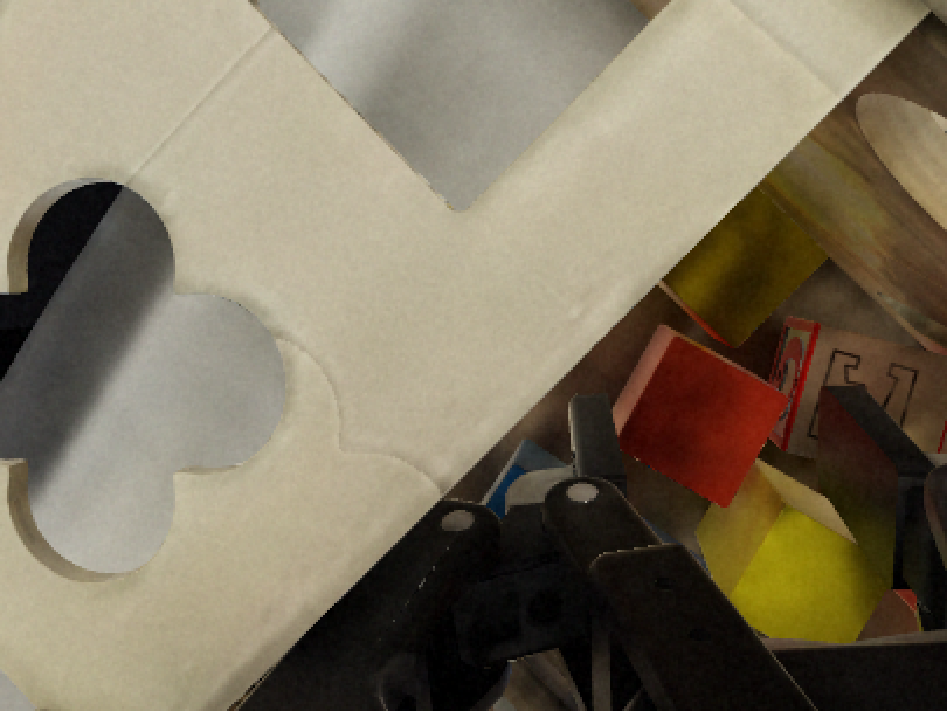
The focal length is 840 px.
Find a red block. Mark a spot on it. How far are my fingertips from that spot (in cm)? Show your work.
Where the fingertips would meet: pixel (711, 428), depth: about 16.9 cm
Red block: pixel (723, 417), depth: about 16.7 cm
Forward = object depth - fingertip depth = 16.7 - 16.9 = -0.2 cm
Right of the fingertips: about 0.2 cm
Down from the fingertips: about -0.2 cm
Total distance = sqrt(forward^2 + right^2 + down^2) = sqrt((-0.2)^2 + 0.2^2 + (-0.2)^2) = 0.3 cm
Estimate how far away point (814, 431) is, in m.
0.17
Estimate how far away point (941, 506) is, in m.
0.11
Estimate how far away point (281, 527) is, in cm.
9.2
